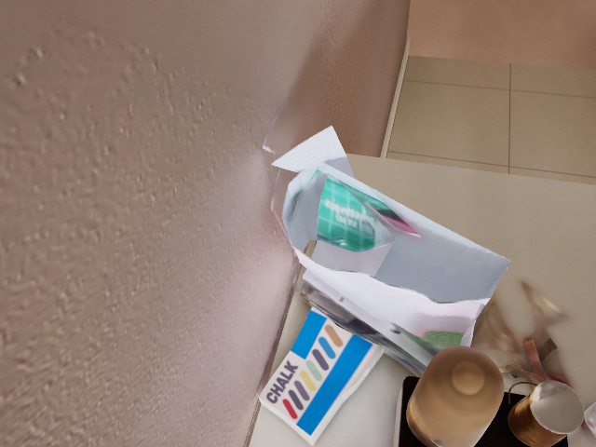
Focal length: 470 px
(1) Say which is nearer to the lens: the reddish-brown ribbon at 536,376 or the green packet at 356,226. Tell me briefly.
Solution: I'd say the green packet.
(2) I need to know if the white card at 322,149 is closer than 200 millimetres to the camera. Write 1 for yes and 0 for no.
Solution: 0
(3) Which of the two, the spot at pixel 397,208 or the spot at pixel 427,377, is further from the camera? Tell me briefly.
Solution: The spot at pixel 397,208 is further away.
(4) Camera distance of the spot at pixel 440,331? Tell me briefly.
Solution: 454 millimetres or so.
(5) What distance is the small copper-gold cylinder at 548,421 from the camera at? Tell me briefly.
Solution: Somewhere near 396 millimetres.
